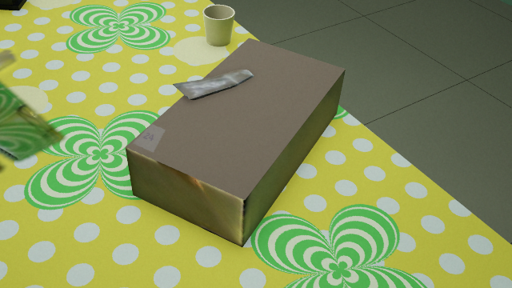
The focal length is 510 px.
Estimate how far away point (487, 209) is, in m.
1.497
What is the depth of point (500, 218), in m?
1.474
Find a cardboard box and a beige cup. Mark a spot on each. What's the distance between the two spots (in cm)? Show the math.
Cardboard box: at (208, 183), depth ≈ 49.1 cm
Beige cup: at (217, 38), depth ≈ 80.2 cm
Gap in the image plane ≈ 20.4 cm
Depth gap = 80.2 - 49.1 = 31.1 cm
Total distance = sqrt(gap in the image plane^2 + depth gap^2) = sqrt(20.4^2 + 31.1^2) = 37.2 cm
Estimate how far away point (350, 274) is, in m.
0.509
